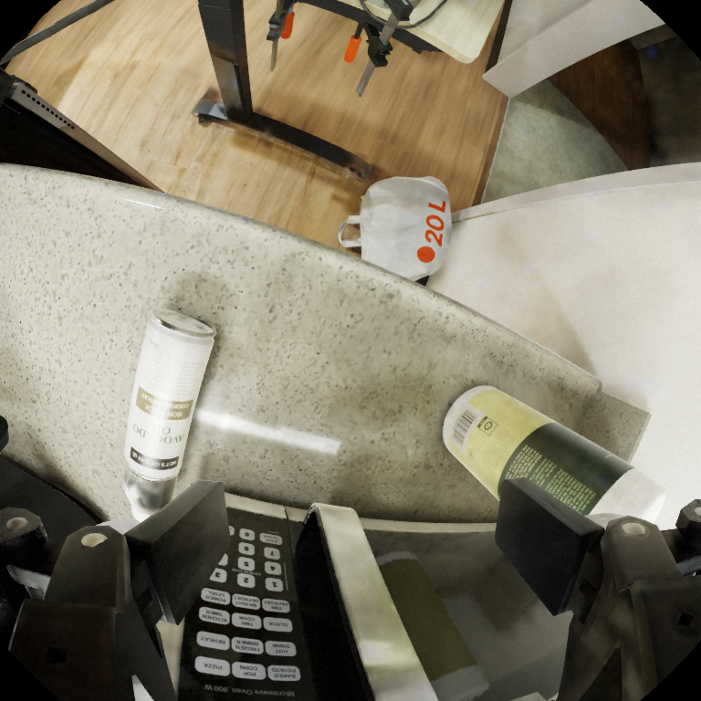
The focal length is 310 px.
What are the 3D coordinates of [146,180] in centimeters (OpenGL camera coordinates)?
(-47.3, 39.4, -54.3)

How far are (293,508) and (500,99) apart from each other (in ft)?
5.822

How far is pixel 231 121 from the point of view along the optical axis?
82.4 cm

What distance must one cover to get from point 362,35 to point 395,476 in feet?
5.234

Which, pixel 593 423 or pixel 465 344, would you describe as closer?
pixel 465 344

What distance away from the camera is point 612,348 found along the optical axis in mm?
376

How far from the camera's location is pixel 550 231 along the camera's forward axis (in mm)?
562

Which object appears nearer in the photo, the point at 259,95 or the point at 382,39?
the point at 382,39

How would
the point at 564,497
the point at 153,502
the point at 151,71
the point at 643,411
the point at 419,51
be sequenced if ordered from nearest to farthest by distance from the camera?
the point at 564,497 < the point at 153,502 < the point at 643,411 < the point at 151,71 < the point at 419,51

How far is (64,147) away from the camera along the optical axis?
242 millimetres

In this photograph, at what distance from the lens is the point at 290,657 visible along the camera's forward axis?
0.364ft

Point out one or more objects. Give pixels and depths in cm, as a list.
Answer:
- white plastic bag (415, 227): 87.2 cm
- white cylindrical container (162, 386): 18.6 cm

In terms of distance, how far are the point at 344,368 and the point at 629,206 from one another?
23.16 inches

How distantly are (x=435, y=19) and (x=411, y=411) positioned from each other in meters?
0.530

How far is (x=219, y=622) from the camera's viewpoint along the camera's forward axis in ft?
0.386

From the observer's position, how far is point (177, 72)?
2.454ft

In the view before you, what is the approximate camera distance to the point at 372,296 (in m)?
0.261

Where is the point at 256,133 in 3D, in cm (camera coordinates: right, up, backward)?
(-32.3, 74.0, -85.9)
